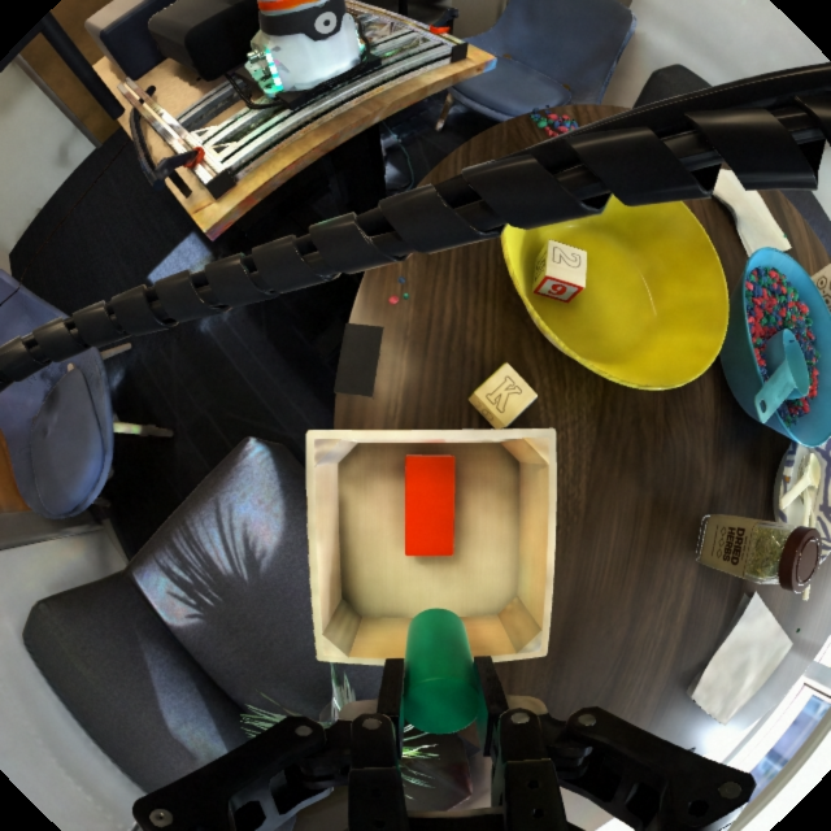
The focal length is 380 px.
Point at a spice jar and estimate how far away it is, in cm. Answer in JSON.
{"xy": [760, 539], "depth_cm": 17.1}
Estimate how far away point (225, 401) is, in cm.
131.4
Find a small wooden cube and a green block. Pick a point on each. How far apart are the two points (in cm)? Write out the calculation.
Small wooden cube: pixel (510, 392), depth ≈ 22.4 cm
Green block: pixel (442, 643), depth ≈ 12.8 cm
Difference across the image ≈ 11.3 cm
Depth difference = 22.4 − 12.8 = 9.6 cm
Straight-line distance = √(difference across the image² + depth difference²) = √(11.3² + 9.6²) = 14.8 cm
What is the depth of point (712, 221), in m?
0.273
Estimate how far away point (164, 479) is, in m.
1.282
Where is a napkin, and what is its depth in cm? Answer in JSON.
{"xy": [747, 669], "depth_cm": 21.1}
